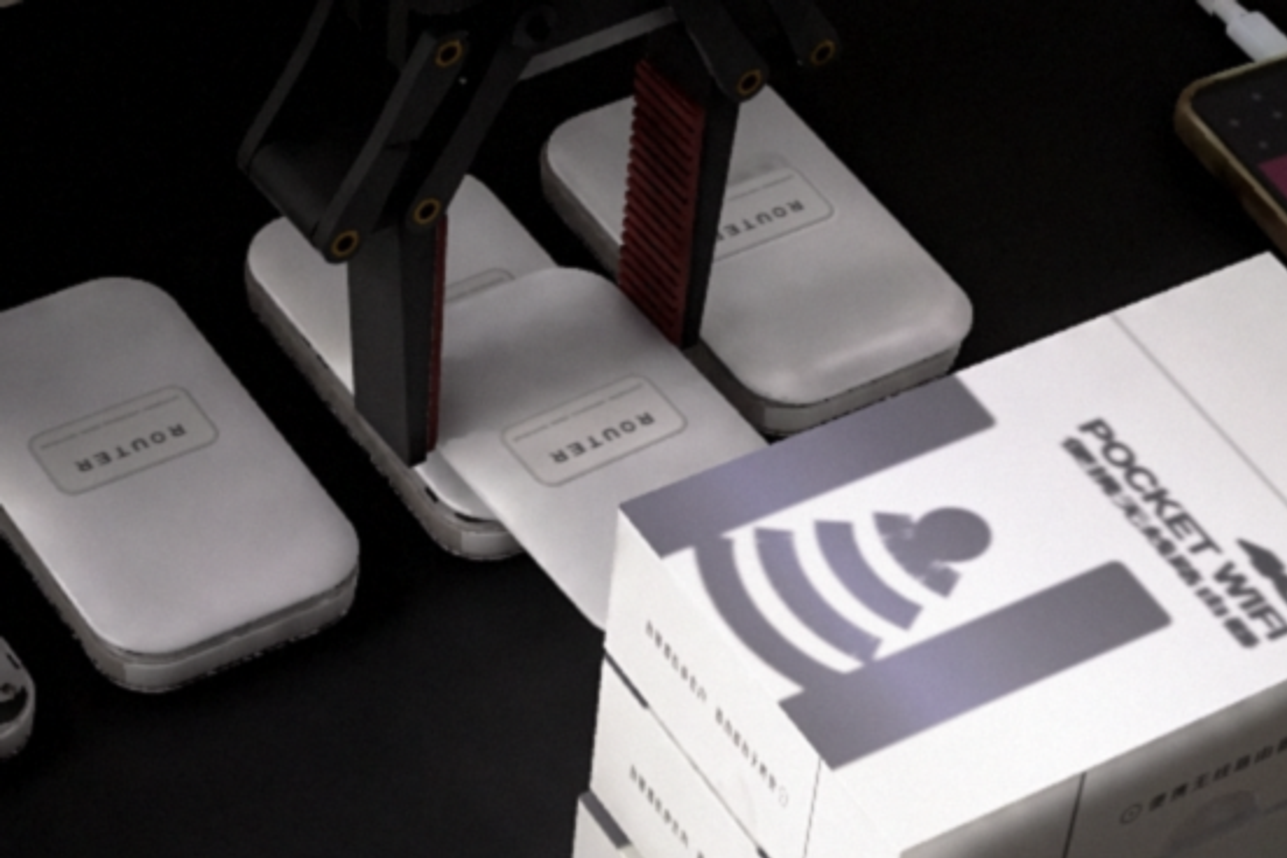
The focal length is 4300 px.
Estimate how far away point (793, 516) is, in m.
0.728
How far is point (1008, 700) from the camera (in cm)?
70.6
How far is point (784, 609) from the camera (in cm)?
71.3
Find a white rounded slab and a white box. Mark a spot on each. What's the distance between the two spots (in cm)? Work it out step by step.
White rounded slab: pixel (199, 542), depth ≈ 93.5 cm
White box: pixel (924, 588), depth ≈ 72.0 cm
Offset in the image plane ≈ 15.7 cm
Depth offset = 93.5 − 72.0 = 21.5 cm
Straight-line distance = √(offset in the image plane² + depth offset²) = √(15.7² + 21.5²) = 26.6 cm
